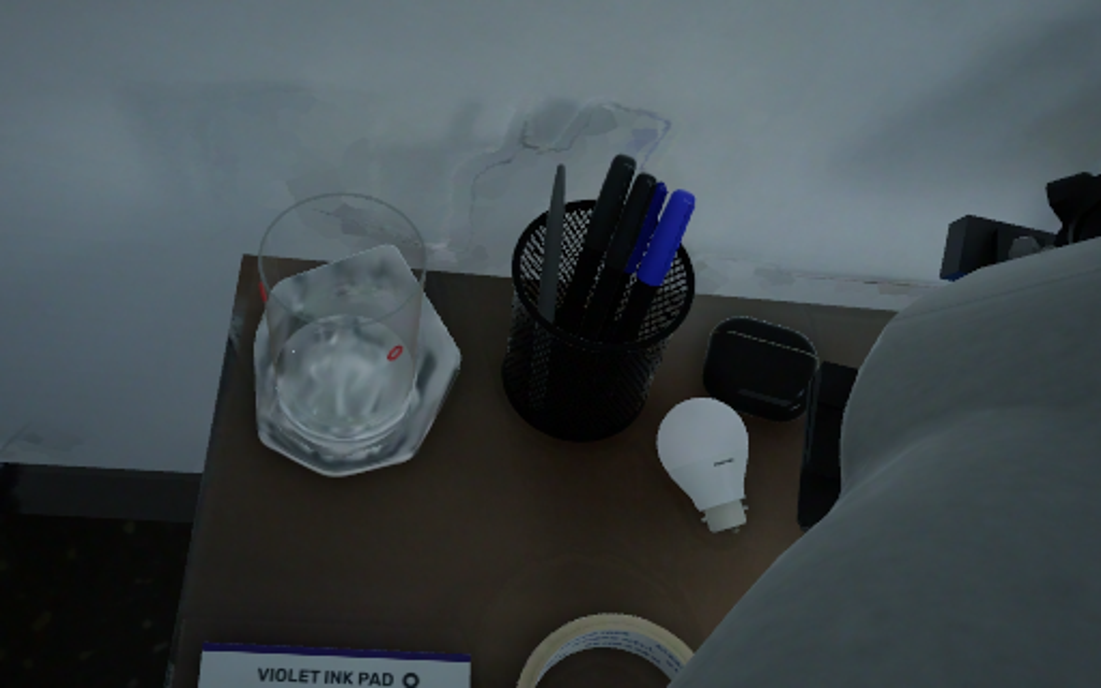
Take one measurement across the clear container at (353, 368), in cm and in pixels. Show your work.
Real size ~ 6.6 cm
Opposite edges: (266, 321), (419, 321)
Apparent size = 419 - 266 = 153 px
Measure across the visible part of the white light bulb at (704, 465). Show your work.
Real size ~ 4.1 cm
Opposite edges: (662, 465), (746, 465)
Apparent size = 746 - 662 = 84 px
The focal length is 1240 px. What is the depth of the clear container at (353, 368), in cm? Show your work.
Depth = focal length * real size / apparent size = 1240 * 6.6 / 153 = 53.5 cm
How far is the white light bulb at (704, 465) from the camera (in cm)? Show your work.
Depth = focal length * real size / apparent size = 1240 * 4.1 / 84 = 60.5 cm
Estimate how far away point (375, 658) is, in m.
0.550
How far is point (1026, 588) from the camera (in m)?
0.171
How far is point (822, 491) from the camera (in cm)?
48.3
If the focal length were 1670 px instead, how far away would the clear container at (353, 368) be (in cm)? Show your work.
Depth = focal length * real size / apparent size = 1670 * 6.6 / 153 = 72.0 cm
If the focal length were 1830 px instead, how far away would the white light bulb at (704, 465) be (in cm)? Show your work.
Depth = focal length * real size / apparent size = 1830 * 4.1 / 84 = 89.3 cm
